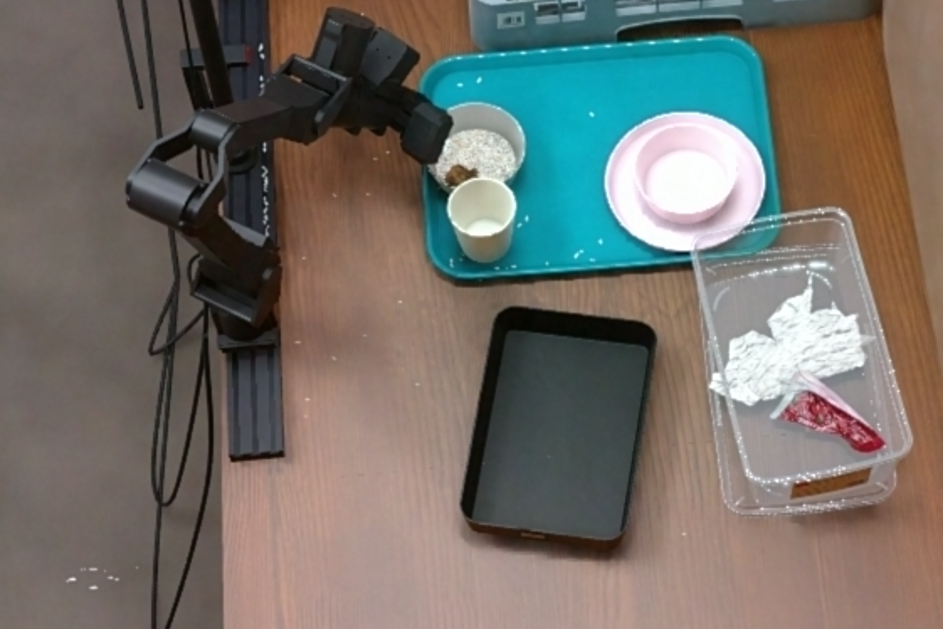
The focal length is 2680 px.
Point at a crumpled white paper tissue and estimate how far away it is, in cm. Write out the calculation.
Position in the image: (831, 342)
Edge pixels: (729, 359), (845, 316)
Span in the image = √((845 − 729)² + (359 − 316)²) = 124 px
Actual span ≈ 14.1 cm
Depth = focal length × actual span / span in the image = 2680 × 14.1 / 124 = 304.7 cm
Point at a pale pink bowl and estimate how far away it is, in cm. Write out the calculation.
Position in the image: (674, 169)
Edge pixels: (639, 149), (729, 194)
Span in the image = √((729 − 639)² + (194 − 149)²) = 101 px
Actual span ≈ 12.1 cm
Depth = focal length × actual span / span in the image = 2680 × 12.1 / 101 = 321.1 cm
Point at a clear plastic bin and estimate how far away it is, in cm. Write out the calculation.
Position in the image: (767, 258)
Edge pixels: (765, 216), (838, 494)
Span in the image = √((838 − 765)² + (494 − 216)²) = 287 px
Actual span ≈ 32.6 cm
Depth = focal length × actual span / span in the image = 2680 × 32.6 / 287 = 304.4 cm
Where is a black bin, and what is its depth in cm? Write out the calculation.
Position in the image: (572, 389)
Edge pixels: (475, 413), (641, 439)
Span in the image = √((641 − 475)² + (439 − 413)²) = 168 px
Actual span ≈ 18.7 cm
Depth = focal length × actual span / span in the image = 2680 × 18.7 / 168 = 298.3 cm
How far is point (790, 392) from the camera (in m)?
2.979
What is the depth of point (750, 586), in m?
2.898
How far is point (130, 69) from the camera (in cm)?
410.8
